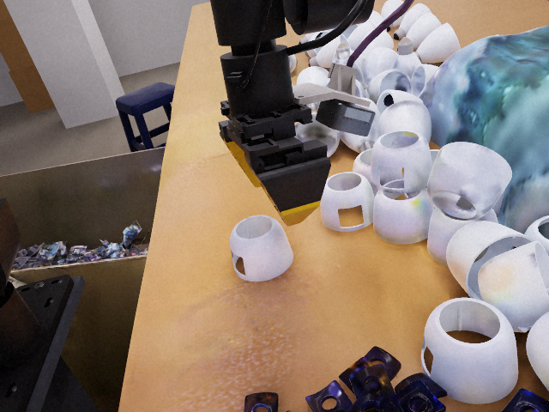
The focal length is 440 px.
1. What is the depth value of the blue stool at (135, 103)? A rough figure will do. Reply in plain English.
Seen from the camera, the blue stool at (135, 103) lies at a depth of 221 cm.
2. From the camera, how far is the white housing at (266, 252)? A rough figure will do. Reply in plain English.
The z-distance from the camera to the white housing at (266, 252) is 45 cm.
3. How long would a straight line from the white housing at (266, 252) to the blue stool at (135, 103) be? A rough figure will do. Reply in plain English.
The distance from the white housing at (266, 252) to the blue stool at (135, 103) is 197 cm.
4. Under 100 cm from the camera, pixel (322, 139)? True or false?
True
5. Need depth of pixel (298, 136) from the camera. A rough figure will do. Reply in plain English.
Looking through the camera, pixel (298, 136) is about 68 cm away.
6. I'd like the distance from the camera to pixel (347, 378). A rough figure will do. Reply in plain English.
The camera sees pixel (347, 378) at a depth of 34 cm.
